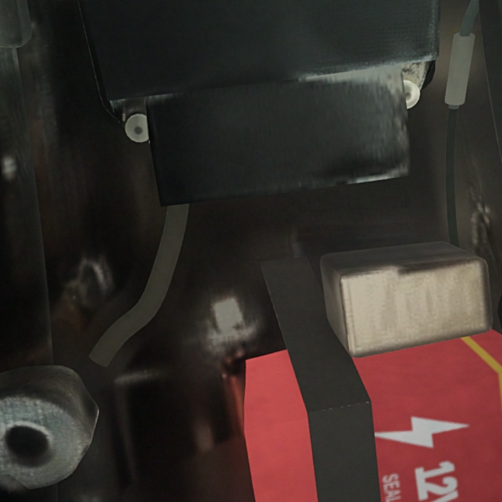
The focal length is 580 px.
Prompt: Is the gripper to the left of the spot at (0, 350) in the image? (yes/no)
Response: No

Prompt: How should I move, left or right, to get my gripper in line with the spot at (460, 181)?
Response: right

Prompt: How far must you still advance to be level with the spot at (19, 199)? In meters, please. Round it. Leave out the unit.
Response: 0.07

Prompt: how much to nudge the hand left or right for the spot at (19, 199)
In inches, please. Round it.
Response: left: 3

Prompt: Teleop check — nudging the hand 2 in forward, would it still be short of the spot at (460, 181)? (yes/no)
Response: Yes

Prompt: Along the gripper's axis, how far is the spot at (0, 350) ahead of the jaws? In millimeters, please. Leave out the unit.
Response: 37

